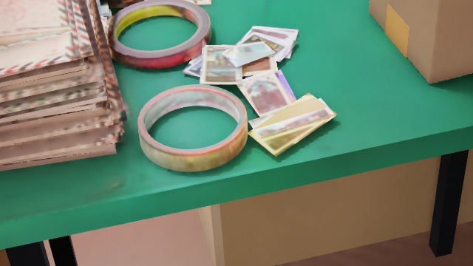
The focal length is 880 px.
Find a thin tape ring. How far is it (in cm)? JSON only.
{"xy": [224, 147], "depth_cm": 66.4}
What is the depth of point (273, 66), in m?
0.753
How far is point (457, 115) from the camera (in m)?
0.706
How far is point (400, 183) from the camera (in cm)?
148.2
